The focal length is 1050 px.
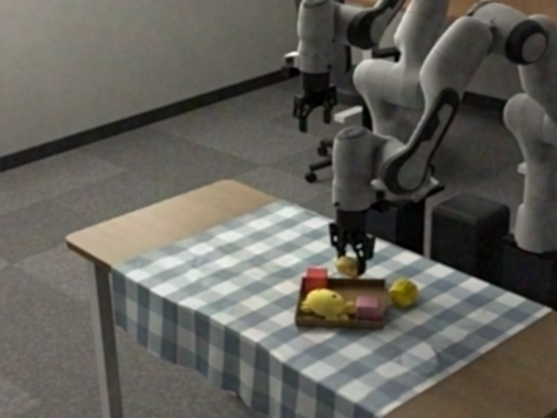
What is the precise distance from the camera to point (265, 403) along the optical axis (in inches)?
92.92

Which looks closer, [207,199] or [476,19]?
[476,19]

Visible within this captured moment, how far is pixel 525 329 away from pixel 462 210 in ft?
1.961

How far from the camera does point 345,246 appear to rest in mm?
2490

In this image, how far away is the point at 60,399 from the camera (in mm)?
3437

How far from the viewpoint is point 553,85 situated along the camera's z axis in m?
2.470

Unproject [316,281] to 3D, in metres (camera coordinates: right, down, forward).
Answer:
(0.091, 0.172, 2.494)

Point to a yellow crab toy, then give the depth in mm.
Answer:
(325,305), 2385 mm

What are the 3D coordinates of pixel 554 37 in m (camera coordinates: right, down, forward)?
(0.634, -0.394, 2.407)

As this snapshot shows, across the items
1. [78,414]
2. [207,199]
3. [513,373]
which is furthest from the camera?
[78,414]

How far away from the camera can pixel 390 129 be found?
115.25 inches

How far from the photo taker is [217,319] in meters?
2.425

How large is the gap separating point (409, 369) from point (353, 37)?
85.4 cm

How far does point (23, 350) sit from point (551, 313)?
2033 mm

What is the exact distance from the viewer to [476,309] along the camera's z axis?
244.0cm

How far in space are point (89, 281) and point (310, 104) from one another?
80.8 cm

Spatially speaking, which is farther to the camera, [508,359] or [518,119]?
[518,119]

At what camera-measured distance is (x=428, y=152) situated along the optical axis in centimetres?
229.7
